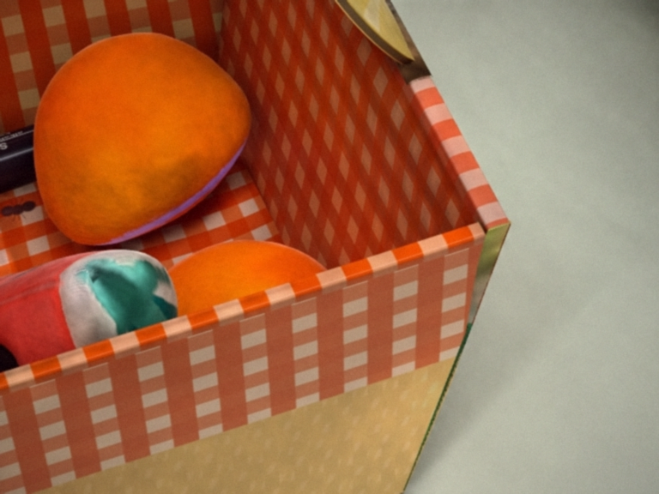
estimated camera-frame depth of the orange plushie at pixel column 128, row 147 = 0.61 m.
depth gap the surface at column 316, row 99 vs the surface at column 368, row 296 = 0.08 m.
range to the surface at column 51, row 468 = 0.53 m.
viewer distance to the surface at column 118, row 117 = 0.61 m.
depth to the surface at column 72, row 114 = 0.61 m.
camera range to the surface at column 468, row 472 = 0.60 m.
